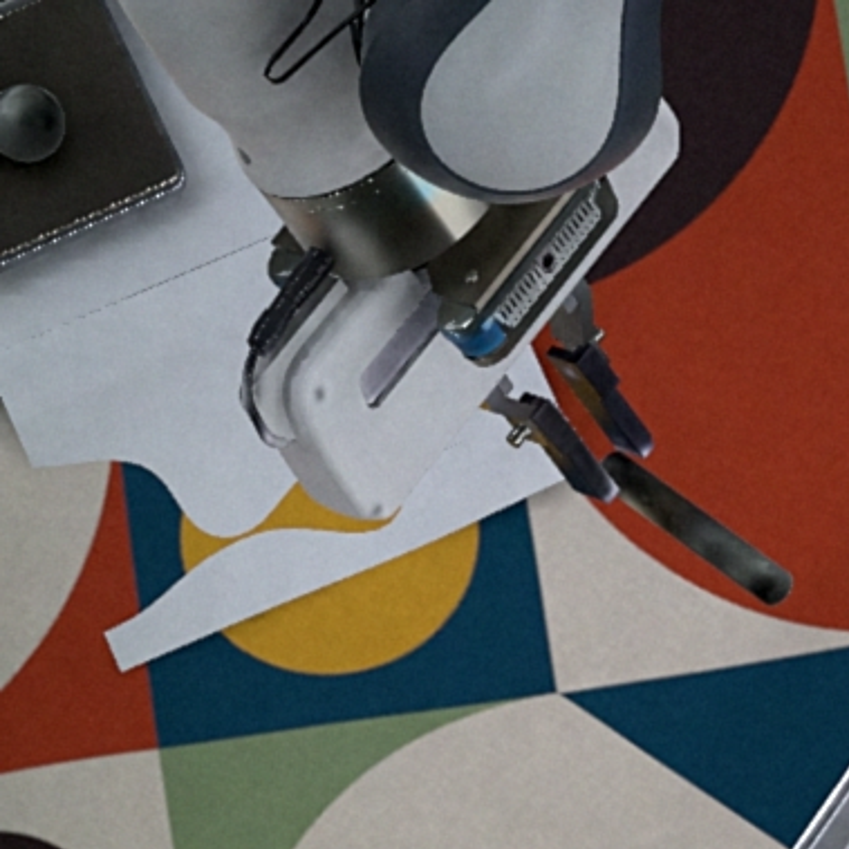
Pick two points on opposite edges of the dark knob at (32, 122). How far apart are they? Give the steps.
True size ≈ 3.1 cm
Endpoints: (32, 85), (32, 160)
Size in the image = 160 - 85 = 75 px
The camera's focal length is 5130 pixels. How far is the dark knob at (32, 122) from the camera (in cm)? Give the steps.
Depth = focal length * true size / size in the image = 5130 * 3.1 / 75 = 212.0 cm
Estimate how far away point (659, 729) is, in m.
2.117
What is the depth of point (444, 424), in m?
1.906
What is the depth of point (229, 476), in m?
2.135
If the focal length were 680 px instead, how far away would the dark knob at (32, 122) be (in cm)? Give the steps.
Depth = focal length * true size / size in the image = 680 * 3.1 / 75 = 28.1 cm
